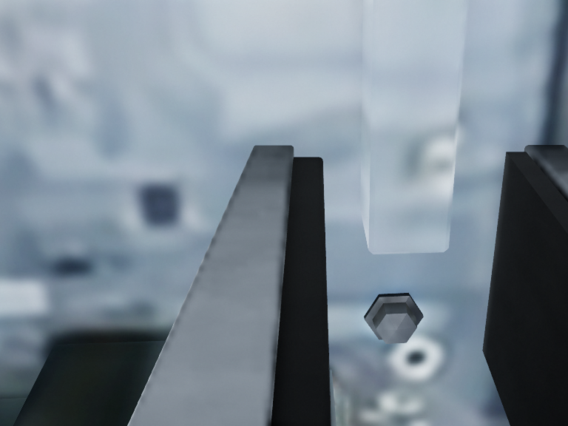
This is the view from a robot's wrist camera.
Of the point at (322,295) and the hexagonal screw at (388,318), the one nearer the lens is the point at (322,295).
Of the point at (437,396) and the point at (441,202), the one nearer the lens is the point at (441,202).
The point at (67,72) lies at roughly eight centimetres from the camera.
Relative to the camera, the point at (69,140) sits at a depth of eight centimetres.
The point at (166,185) is at a depth of eight centimetres.
The point at (20,134) is at a depth of eight centimetres.
